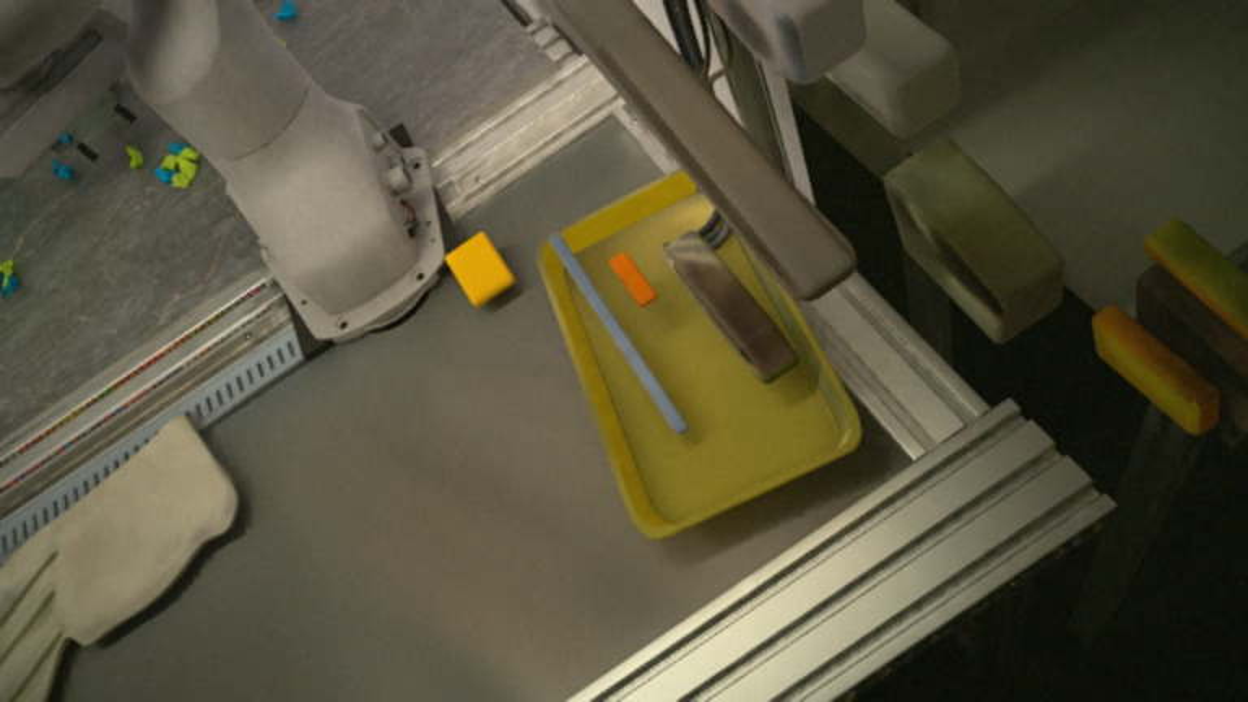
Order the yellow box and the long blue-grey rod by distance to the camera: which is closest?
A) the yellow box
B) the long blue-grey rod
B
quick check: the small orange block at pixel <644, 296> or the cream work glove closer to cam?
A) the small orange block
B) the cream work glove
A
open gripper how much for the yellow box?
A) 22 millimeters
B) 40 millimeters
C) 128 millimeters
D) 72 millimeters
B
Could a parallel gripper set to 70 millimeters close around the brownish-grey block at pixel <704, 288>?
A) Yes
B) No
A
